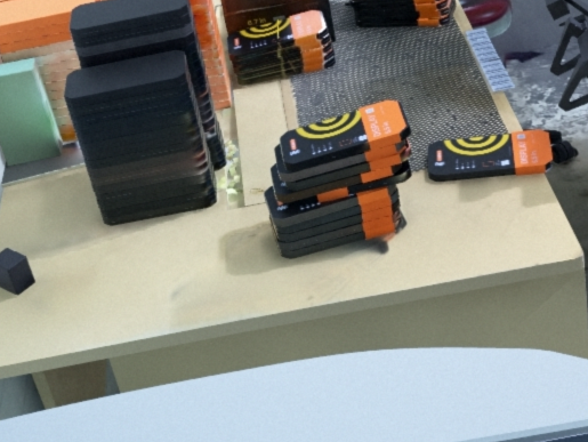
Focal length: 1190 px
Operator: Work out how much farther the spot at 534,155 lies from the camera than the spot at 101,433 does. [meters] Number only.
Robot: 0.93
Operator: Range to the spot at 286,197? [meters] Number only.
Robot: 1.53
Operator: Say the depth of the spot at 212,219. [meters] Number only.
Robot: 1.68
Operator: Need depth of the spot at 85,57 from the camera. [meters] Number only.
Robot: 1.65
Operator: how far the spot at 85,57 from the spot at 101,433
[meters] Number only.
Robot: 1.02
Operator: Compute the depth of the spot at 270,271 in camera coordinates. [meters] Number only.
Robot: 1.56
